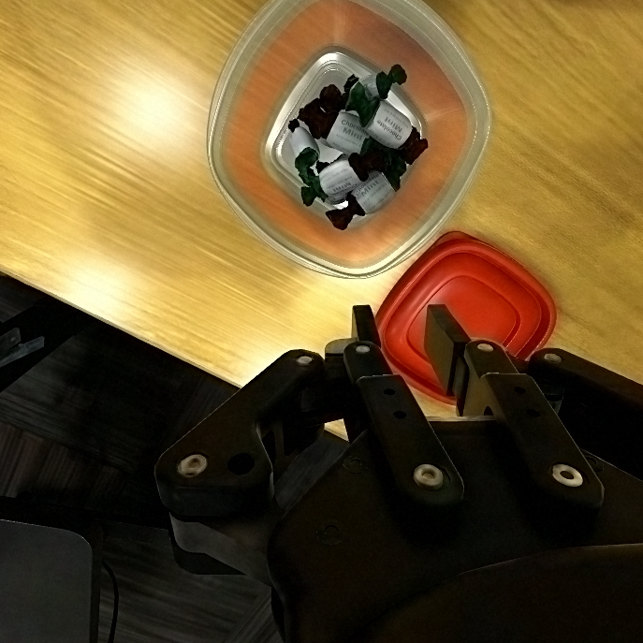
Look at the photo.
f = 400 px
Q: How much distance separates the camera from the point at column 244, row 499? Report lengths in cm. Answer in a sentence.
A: It's about 7.9 centimetres away.
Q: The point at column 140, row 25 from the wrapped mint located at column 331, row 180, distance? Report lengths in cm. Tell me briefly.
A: Close to 13.6 centimetres.
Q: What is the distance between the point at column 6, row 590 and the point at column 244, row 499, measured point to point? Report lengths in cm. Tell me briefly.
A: ~39.6 centimetres
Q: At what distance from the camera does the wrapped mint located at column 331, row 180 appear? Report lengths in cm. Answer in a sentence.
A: Its depth is about 22.4 centimetres.
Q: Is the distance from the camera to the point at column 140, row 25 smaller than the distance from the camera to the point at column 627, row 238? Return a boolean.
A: true
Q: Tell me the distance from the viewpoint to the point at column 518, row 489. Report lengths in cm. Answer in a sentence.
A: The camera is 7.9 centimetres from the point at column 518, row 489.
